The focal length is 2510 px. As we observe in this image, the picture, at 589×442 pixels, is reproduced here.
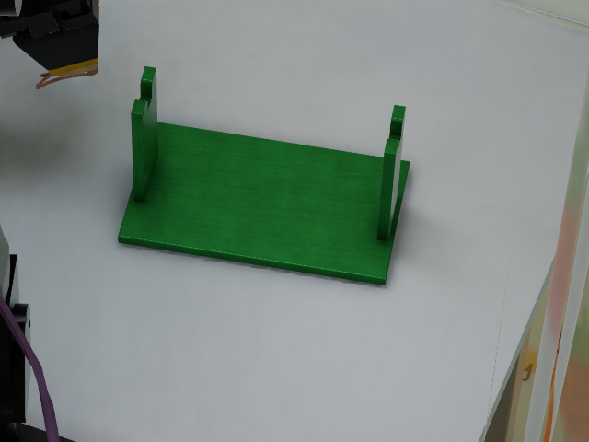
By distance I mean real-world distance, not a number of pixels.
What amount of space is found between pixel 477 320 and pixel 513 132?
0.176 m

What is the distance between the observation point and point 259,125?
181.1 centimetres

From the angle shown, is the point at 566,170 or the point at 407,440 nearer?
the point at 407,440

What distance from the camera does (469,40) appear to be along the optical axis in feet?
6.139

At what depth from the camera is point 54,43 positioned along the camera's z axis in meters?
1.698

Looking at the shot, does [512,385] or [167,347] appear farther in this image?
[512,385]

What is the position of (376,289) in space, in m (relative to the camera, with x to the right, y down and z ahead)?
(0.056, 0.047, 1.718)

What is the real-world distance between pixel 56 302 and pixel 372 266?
0.217 metres

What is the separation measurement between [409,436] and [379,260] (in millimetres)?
142

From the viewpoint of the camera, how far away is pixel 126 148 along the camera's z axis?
1793 millimetres

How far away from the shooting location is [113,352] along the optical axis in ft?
5.503

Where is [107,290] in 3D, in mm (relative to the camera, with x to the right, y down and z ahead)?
(-128, 47, 1711)

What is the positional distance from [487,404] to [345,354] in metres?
0.102

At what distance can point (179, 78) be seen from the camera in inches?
72.36

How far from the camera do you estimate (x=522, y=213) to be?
1.765m

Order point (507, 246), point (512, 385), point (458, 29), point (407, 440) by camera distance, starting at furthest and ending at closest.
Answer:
point (512, 385)
point (458, 29)
point (507, 246)
point (407, 440)

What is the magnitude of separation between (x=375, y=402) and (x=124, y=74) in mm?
342

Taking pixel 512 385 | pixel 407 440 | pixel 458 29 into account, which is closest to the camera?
pixel 407 440

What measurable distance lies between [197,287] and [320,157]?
0.141 m

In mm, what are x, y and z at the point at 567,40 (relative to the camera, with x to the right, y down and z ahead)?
(204, -135, 1875)

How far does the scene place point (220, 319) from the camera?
5.570 ft

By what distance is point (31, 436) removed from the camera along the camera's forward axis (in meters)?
1.596

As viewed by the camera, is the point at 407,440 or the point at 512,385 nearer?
the point at 407,440
